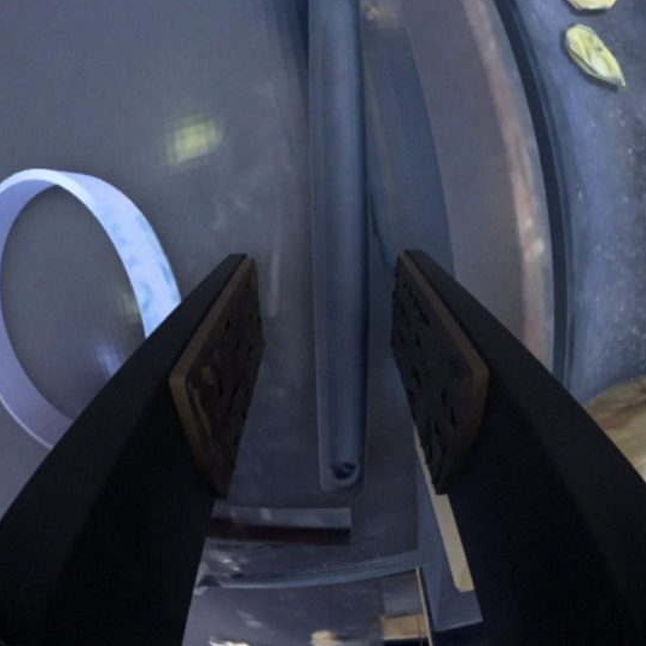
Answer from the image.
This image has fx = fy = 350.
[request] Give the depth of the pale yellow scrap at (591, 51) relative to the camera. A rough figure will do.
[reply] approximately 0.04 m
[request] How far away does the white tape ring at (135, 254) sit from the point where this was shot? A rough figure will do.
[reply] approximately 0.08 m
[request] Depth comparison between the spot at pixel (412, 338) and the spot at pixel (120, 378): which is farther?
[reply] the spot at pixel (412, 338)
